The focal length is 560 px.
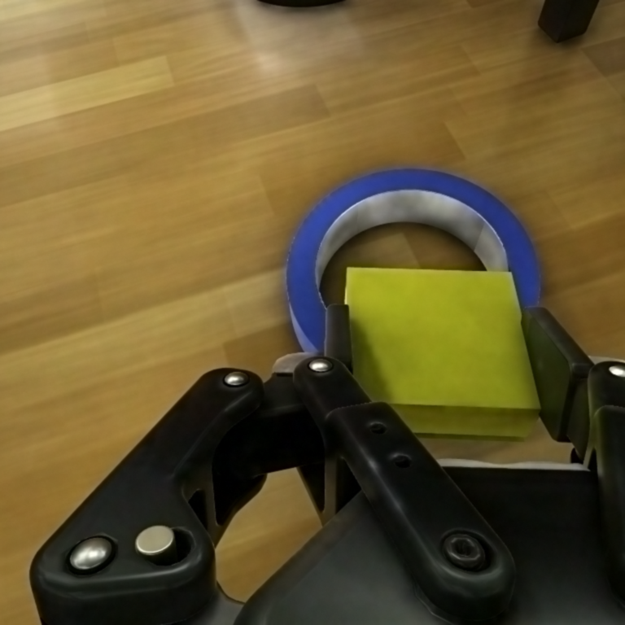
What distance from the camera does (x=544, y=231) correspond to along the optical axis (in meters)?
0.26

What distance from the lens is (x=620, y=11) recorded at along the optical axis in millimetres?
323

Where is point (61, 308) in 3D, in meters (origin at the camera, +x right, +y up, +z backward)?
(-0.110, 0.002, -0.248)

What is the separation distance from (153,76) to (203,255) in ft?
0.41

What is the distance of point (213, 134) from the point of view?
29.2 centimetres

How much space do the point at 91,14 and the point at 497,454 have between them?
1.103 feet

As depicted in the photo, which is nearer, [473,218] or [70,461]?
[70,461]

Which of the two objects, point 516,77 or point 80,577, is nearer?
point 80,577

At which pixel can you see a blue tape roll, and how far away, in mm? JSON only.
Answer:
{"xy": [461, 205], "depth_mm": 238}

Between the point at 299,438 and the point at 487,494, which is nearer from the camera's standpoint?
the point at 487,494

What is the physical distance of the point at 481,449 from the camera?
213 millimetres

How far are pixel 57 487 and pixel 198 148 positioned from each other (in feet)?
0.56

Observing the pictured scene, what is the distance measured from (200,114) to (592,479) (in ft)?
0.88

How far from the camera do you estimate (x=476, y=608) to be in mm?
66

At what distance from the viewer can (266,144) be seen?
11.32 inches

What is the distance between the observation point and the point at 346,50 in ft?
1.04

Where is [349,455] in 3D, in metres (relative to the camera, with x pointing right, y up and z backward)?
(0.006, -0.023, -0.092)

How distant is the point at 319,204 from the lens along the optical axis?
0.24 metres
